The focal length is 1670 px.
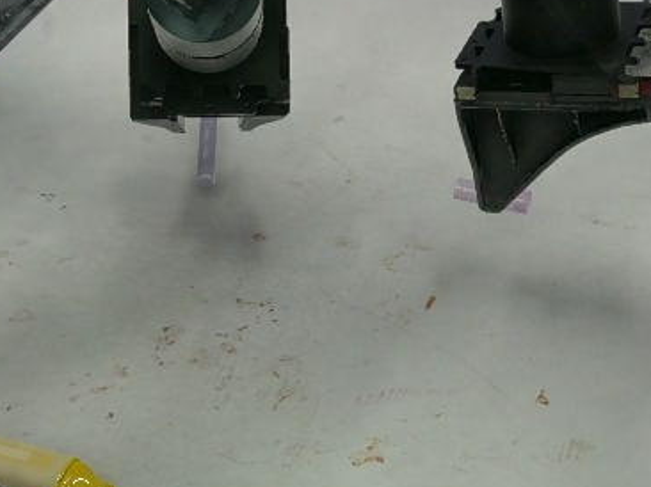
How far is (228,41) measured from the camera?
0.794m

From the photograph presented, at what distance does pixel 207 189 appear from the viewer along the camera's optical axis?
0.980 meters

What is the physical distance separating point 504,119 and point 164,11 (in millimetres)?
182

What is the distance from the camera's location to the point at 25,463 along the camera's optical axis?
76.8cm

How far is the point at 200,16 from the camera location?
0.776 m

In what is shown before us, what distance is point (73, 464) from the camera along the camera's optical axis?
770mm

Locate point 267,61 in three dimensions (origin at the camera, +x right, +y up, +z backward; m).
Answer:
(-0.031, 0.097, -0.886)

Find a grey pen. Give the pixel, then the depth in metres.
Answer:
(203, 167), 0.983 metres

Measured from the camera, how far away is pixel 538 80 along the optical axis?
0.829 m

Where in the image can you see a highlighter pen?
(79, 482)

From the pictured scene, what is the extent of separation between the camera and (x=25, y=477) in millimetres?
763

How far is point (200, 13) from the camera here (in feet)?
2.547

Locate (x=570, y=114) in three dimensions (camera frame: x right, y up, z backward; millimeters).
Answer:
(123, 65, -841)

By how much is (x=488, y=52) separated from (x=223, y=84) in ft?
0.484
